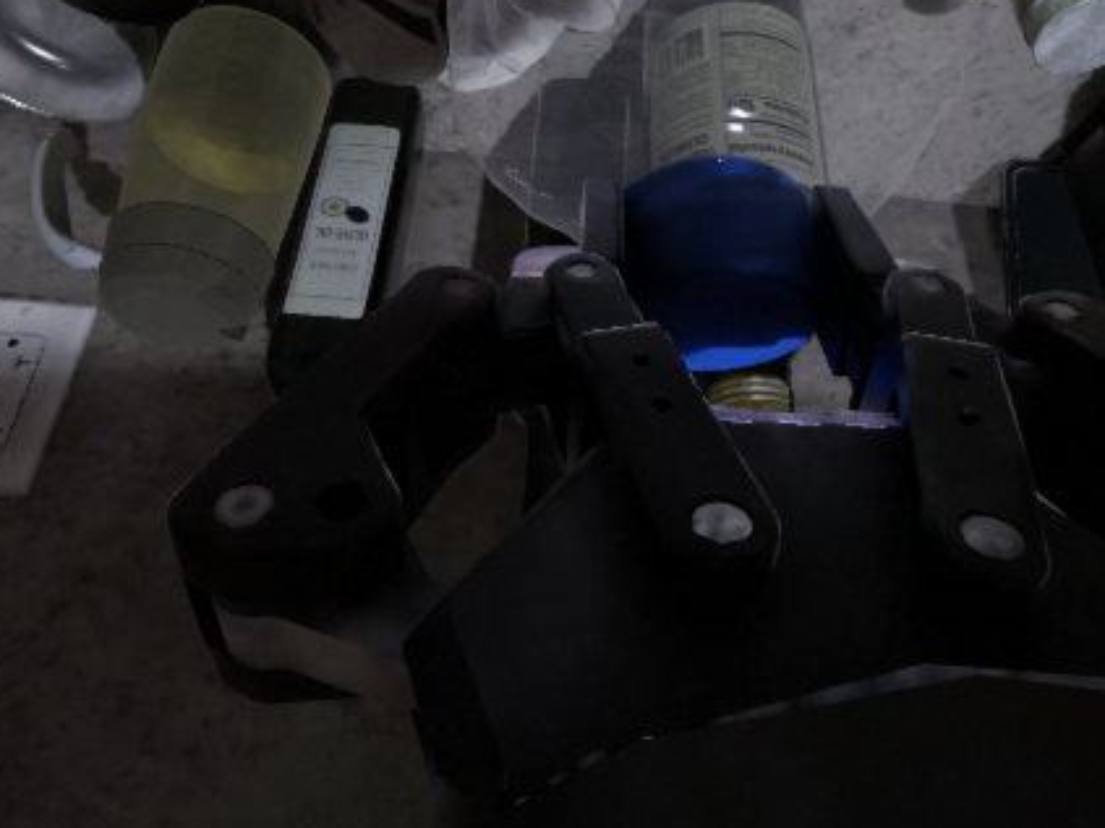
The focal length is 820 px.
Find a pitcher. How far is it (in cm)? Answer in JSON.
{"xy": [189, 236], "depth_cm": 39.6}
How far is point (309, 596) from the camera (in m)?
0.084
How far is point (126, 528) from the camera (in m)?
0.421
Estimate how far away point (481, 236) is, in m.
0.538
